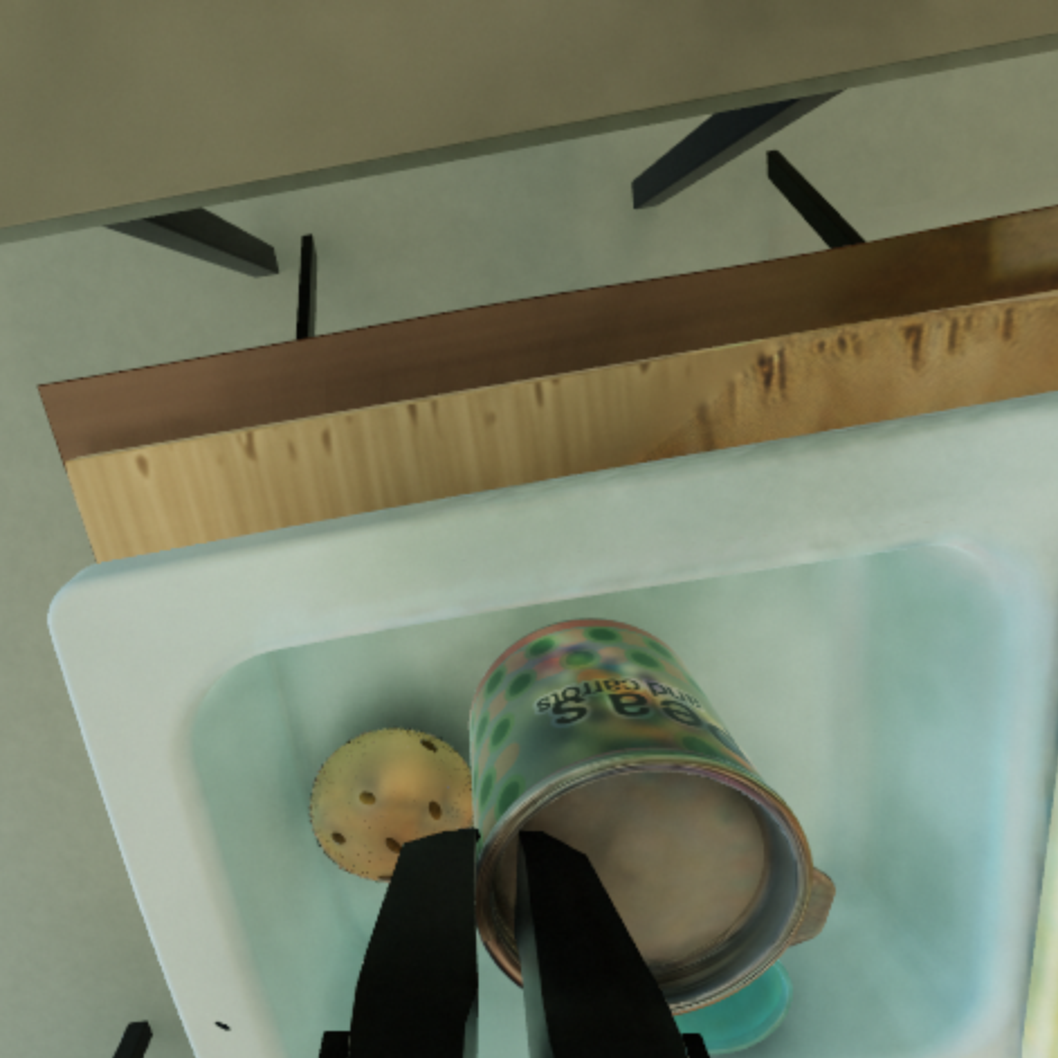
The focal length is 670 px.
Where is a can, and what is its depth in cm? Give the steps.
Location: (546, 688)
Edges: (469, 753), (702, 689)
Span in the image = sqrt((702 - 469)**2 + (753 - 689)**2) = 242 px
Real span ~ 5.5 cm
Depth = focal length * real span / span in the image = 670 * 5.5 / 242 = 15.2 cm
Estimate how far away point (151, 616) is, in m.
0.153
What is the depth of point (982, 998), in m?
0.196
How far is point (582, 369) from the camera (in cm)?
23.1
